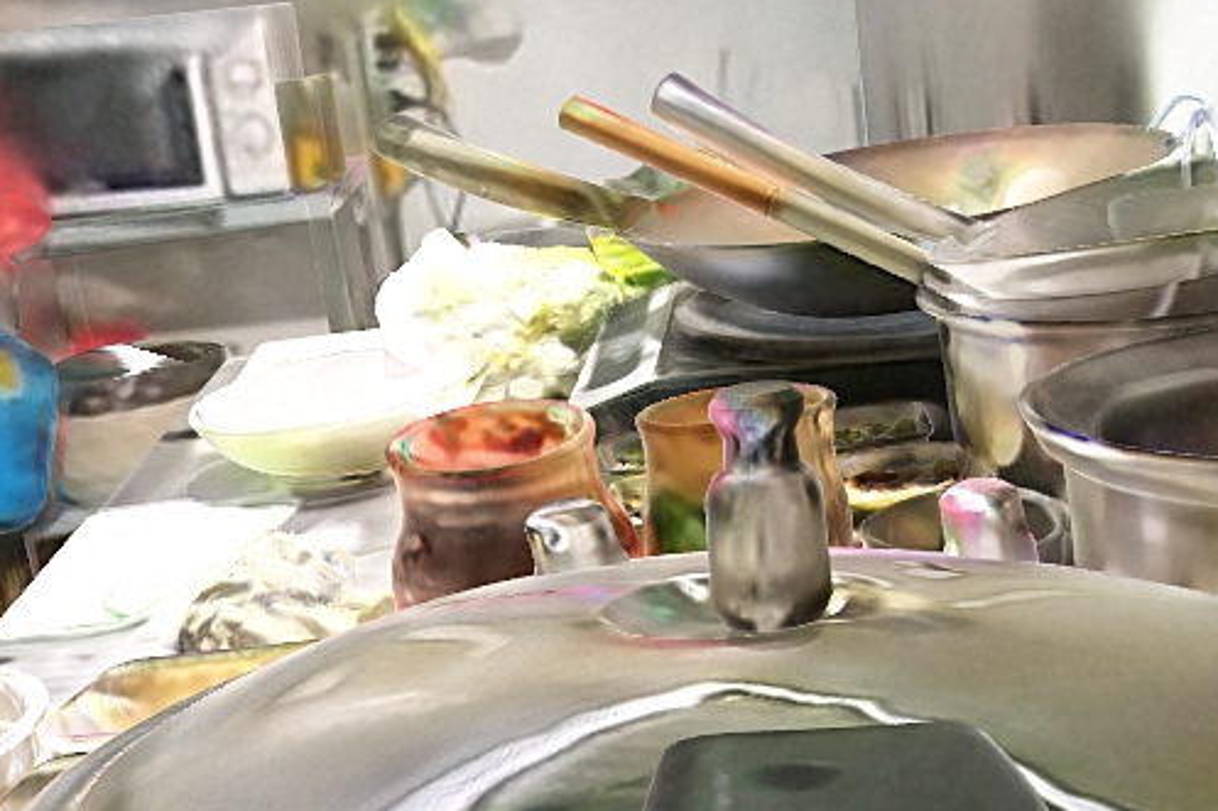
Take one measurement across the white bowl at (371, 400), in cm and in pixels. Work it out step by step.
True span ≈ 19.6 cm
Edge pixels: (203, 439), (482, 383)
Apparent span = sqrt((482 - 203)^2 + (439 - 383)^2) = 285 px
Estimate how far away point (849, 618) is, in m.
0.335
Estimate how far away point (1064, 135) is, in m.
1.426
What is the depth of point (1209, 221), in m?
1.115
